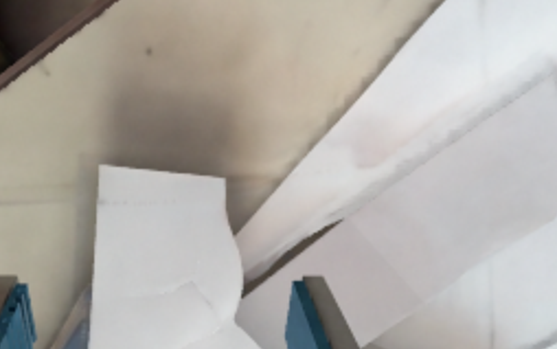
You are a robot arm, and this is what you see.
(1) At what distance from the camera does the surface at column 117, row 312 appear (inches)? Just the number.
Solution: 7
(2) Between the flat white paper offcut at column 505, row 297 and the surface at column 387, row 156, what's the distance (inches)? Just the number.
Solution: 4
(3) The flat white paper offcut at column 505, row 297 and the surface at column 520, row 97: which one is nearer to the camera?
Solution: surface at column 520, row 97
